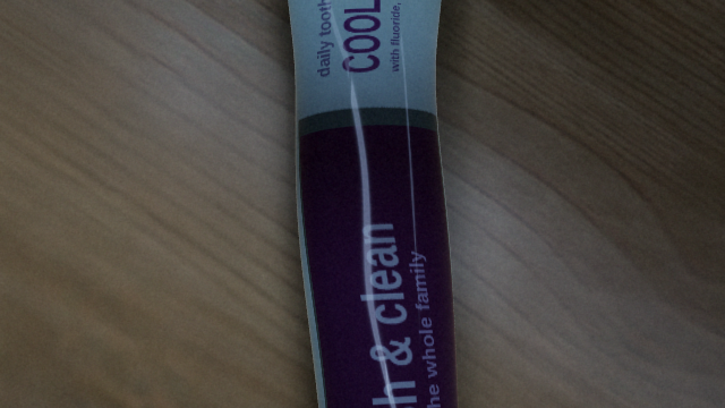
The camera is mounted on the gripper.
viewer distance to the spot at pixel [386, 333] = 7.3 inches.
the spot at pixel [364, 325] z distance from camera = 7.3 inches.
the spot at pixel [410, 349] depth estimate = 7.3 inches.
